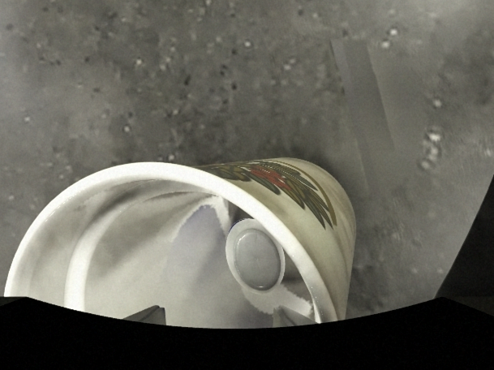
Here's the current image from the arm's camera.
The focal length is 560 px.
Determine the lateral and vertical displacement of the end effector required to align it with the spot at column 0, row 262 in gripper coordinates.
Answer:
left: 13.4 centimeters and down: 13.2 centimeters
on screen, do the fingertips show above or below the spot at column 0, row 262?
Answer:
below
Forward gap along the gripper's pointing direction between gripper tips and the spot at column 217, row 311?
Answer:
6.7 centimeters
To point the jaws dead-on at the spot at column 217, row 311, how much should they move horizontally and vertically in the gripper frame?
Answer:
left: 0.3 centimeters and down: 7.3 centimeters
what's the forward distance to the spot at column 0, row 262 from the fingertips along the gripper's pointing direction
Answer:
15.5 centimeters
